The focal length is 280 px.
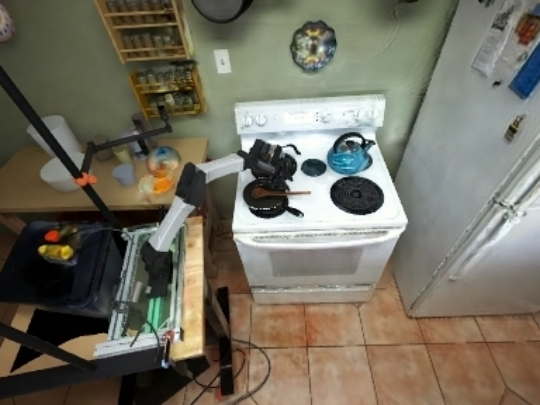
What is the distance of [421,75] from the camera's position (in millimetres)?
1434

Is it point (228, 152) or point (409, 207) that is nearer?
point (409, 207)

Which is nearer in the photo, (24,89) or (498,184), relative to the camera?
(498,184)

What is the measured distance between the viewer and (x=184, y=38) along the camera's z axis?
1220 millimetres

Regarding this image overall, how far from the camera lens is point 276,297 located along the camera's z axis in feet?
5.90

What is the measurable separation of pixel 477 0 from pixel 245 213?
1.20 metres

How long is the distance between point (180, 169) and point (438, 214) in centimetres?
132.5

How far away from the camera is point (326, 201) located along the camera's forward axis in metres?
1.29

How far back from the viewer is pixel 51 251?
36.76 inches

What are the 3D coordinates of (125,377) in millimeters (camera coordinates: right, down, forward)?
(-794, 965, 1562)

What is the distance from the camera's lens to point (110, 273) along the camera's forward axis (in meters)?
1.04

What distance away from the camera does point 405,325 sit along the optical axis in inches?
68.57

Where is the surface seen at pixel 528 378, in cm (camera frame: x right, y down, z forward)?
(141.1, 96.3, 151.2)

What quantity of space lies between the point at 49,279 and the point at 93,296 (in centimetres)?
18.8

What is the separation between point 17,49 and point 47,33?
7.79 inches

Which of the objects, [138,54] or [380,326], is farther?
[380,326]

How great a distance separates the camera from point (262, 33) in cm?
129.6
